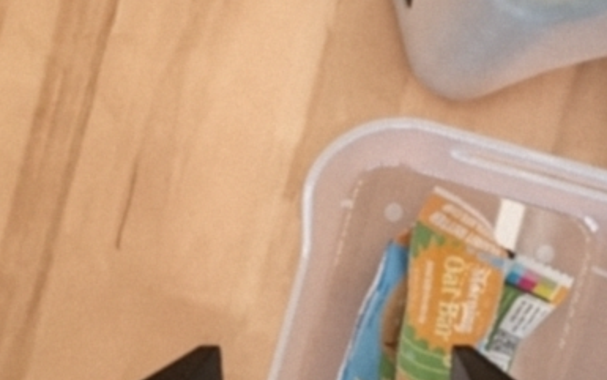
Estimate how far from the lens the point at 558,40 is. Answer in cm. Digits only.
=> 10.9
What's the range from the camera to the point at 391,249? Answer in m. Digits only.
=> 0.162
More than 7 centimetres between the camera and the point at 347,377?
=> Yes
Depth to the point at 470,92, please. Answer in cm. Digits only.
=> 16.0
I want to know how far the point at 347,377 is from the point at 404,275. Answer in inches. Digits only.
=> 1.9
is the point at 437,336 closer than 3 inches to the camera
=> No
